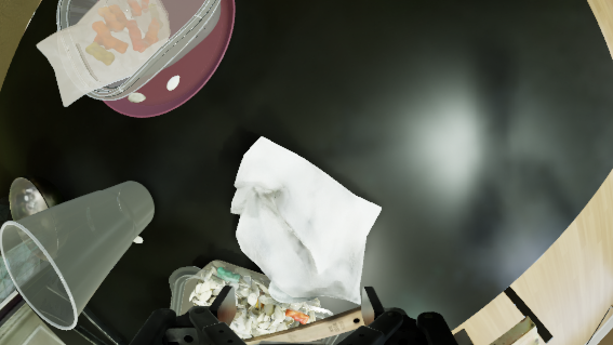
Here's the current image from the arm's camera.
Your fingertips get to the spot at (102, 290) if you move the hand 33 centimeters left, 10 centimeters down and 14 centimeters forward.
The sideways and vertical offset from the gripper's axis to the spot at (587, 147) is 42 centimeters right and 13 centimeters up.
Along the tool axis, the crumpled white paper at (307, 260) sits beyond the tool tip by 11 centimeters.
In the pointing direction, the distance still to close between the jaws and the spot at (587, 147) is 9 centimeters.
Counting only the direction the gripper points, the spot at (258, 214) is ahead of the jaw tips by 11 centimeters.
